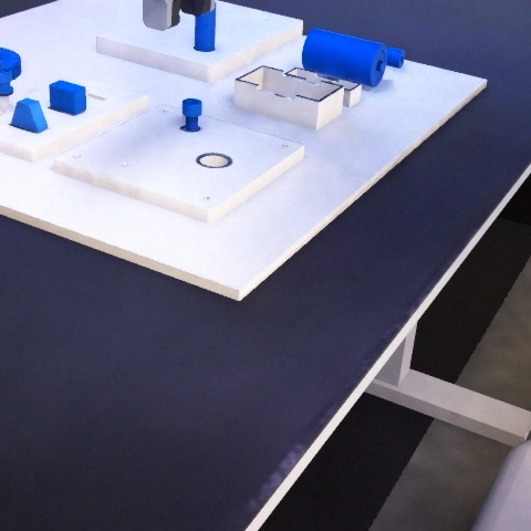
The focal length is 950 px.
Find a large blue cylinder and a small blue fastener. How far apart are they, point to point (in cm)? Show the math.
Large blue cylinder: at (364, 61), depth ≈ 71.0 cm
Small blue fastener: at (194, 107), depth ≈ 59.7 cm
Gap across the image ≈ 12.5 cm
Depth gap = 71.0 − 59.7 = 11.3 cm
Straight-line distance = √(gap across the image² + depth gap²) = √(12.5² + 11.3²) = 16.9 cm
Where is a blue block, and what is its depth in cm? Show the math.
Position in the image: (65, 92)
Edge pixels: (49, 92), (86, 102)
Apparent span = √((86 − 49)² + (102 − 92)²) = 38 px
Physical span ≈ 2.4 cm
Distance = focal length × physical span / apparent span = 950 × 2.4 / 38 = 60.0 cm
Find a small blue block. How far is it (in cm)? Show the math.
Position in the image: (23, 108)
Edge pixels: (14, 109), (45, 118)
Apparent span = √((45 − 14)² + (118 − 109)²) = 32 px
Physical span ≈ 1.9 cm
Distance = focal length × physical span / apparent span = 950 × 1.9 / 32 = 56.4 cm
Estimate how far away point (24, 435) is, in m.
0.375
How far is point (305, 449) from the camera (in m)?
0.382
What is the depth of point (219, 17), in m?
0.806
